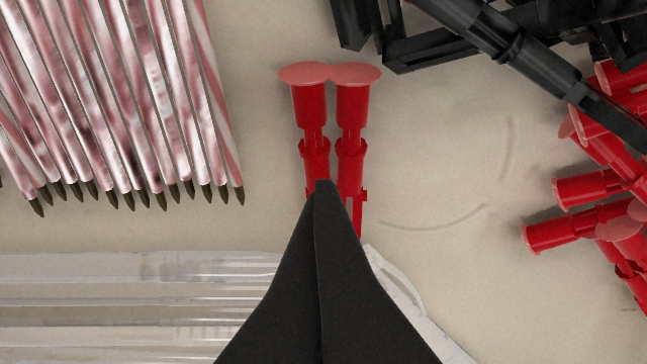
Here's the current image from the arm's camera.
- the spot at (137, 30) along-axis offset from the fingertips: 1 inch
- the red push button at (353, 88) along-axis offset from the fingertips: 1 inch
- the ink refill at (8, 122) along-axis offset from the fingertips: 1 inch
